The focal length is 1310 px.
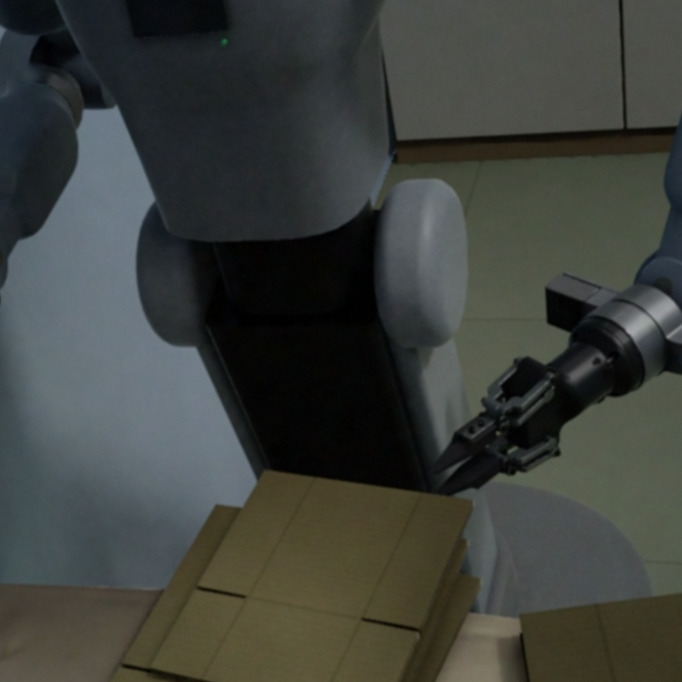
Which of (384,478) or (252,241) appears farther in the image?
(384,478)

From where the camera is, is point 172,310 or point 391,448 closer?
point 172,310

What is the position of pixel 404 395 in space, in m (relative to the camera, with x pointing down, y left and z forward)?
(0.050, -0.058, 1.206)

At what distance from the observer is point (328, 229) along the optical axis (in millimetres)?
1028

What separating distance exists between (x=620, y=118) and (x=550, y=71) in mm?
178

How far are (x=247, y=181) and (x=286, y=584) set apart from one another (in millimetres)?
305

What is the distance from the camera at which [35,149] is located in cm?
113.9

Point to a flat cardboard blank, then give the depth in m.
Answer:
(370, 581), 0.936 m

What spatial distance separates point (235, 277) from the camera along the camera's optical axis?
3.646 ft

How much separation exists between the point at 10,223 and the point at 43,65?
243mm

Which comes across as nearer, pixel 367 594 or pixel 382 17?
pixel 367 594

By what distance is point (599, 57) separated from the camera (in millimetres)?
2740

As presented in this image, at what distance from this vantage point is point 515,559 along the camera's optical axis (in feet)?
5.311

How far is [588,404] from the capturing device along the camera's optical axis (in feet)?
3.495

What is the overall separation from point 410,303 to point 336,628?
29.2 centimetres

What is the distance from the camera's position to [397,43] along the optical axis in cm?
282.2

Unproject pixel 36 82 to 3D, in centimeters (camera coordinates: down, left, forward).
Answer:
(-24.2, 28.5, 123.8)

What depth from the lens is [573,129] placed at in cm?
284.9
